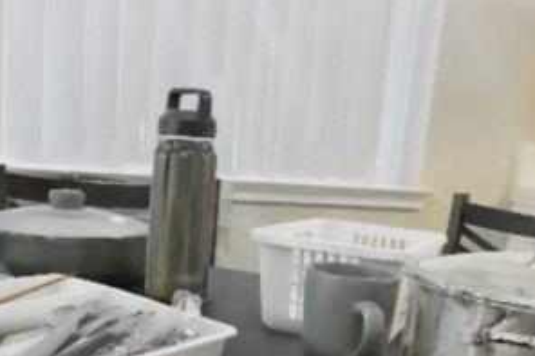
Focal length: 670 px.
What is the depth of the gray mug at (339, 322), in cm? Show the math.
Physical size ≈ 8.1 cm
Endpoints: (302, 316), (389, 330)
Size in pixels = √((389 − 302)² + (330 − 316)²) = 88 px
Distance = focal length × physical size / size in pixels = 670 × 8.1 / 88 = 61.7 cm
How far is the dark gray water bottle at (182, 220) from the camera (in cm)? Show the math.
Physical size ≈ 8.6 cm
Endpoints: (148, 218), (213, 223)
Size in pixels = √((213 − 148)² + (223 − 218)²) = 65 px
Distance = focal length × physical size / size in pixels = 670 × 8.6 / 65 = 88.6 cm
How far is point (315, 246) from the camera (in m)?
0.73
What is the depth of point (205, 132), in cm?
85.2
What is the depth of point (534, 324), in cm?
51.1
